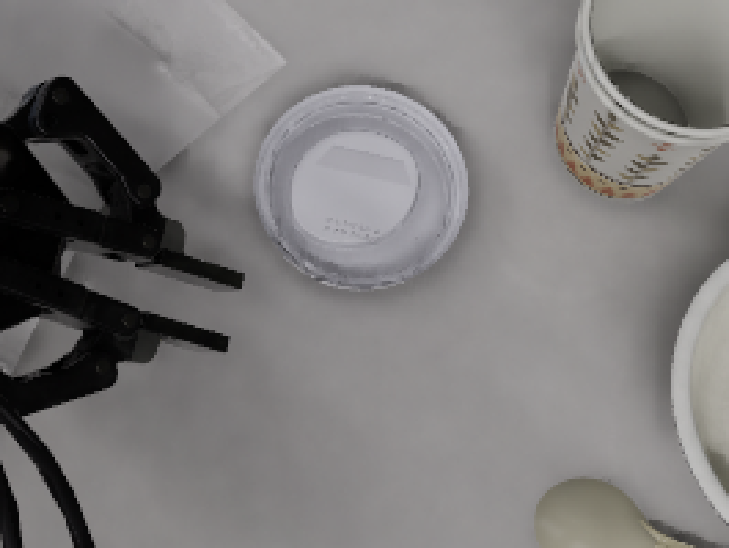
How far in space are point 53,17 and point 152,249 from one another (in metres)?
0.190

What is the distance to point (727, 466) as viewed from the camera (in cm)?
63.7

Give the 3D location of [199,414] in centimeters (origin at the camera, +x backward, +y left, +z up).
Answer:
(-62.4, 7.2, -6.1)

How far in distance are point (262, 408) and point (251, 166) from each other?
0.373 ft

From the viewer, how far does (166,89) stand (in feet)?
2.179

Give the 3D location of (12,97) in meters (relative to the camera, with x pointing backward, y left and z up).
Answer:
(-0.656, 0.164, 0.082)

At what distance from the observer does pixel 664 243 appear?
26.26 inches

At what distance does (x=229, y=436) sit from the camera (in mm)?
623

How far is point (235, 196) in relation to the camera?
2.146ft

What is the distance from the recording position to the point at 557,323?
651 mm

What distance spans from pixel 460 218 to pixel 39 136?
0.209 m

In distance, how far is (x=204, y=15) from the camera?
677 millimetres

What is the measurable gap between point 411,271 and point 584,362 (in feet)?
0.292

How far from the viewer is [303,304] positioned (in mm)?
643
